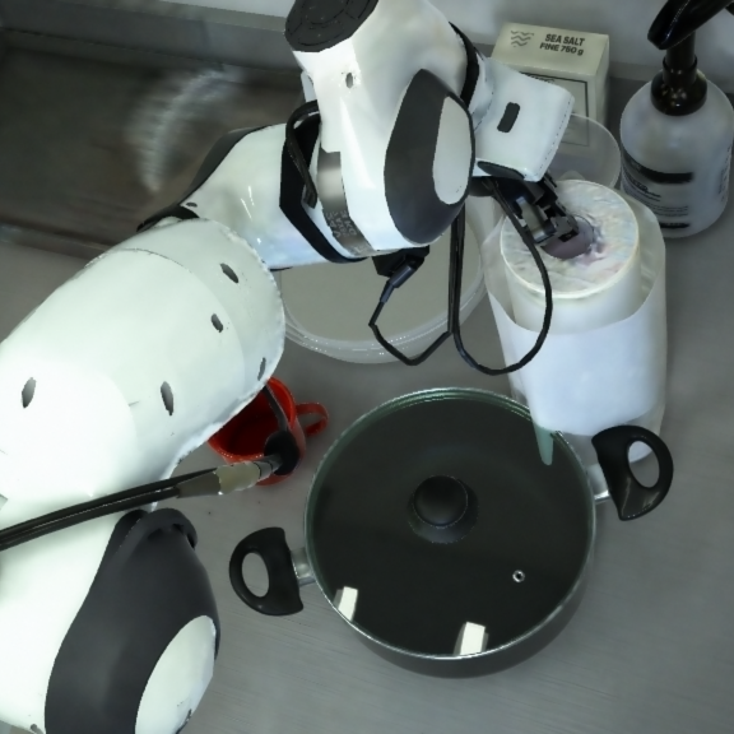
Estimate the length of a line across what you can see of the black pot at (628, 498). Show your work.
Physical size ≈ 8.1 cm
Edges: (618, 425), (643, 515)
Size in pixels = √((643 - 618)² + (515 - 425)²) = 93 px
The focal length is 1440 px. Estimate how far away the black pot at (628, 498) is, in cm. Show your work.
Depth = focal length × physical size / size in pixels = 1440 × 8.1 / 93 = 125.4 cm
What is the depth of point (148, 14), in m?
1.60
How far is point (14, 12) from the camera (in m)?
1.70
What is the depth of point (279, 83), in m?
1.61
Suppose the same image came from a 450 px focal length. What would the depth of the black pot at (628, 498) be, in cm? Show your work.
Depth = focal length × physical size / size in pixels = 450 × 8.1 / 93 = 39.2 cm
